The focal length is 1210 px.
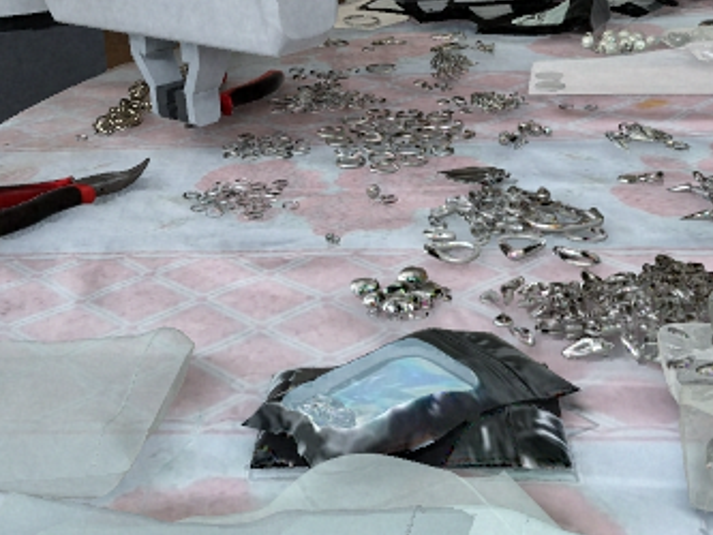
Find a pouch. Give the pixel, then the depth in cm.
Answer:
(405, 409), 37.8 cm

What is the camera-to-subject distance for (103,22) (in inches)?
24.44

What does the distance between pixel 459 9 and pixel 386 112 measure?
248mm

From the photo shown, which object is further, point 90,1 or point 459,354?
point 90,1

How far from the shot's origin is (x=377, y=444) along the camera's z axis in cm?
36.6

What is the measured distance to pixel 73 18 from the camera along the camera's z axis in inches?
25.20

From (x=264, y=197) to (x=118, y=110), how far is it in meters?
0.181

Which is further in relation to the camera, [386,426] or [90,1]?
[90,1]

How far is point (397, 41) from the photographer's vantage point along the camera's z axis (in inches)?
34.85

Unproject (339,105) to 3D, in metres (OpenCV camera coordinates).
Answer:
(-0.010, -0.099, 0.740)

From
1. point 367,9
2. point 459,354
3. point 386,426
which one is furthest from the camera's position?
point 367,9

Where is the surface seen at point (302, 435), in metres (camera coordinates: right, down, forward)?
(-0.016, 0.050, 0.370)

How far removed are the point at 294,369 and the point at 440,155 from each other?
0.252m

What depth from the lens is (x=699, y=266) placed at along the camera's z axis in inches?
18.41

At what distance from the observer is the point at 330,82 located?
0.790 m

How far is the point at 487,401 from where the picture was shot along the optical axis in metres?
0.385

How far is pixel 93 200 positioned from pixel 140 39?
0.091 metres

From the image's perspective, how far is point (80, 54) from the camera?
3.369 feet
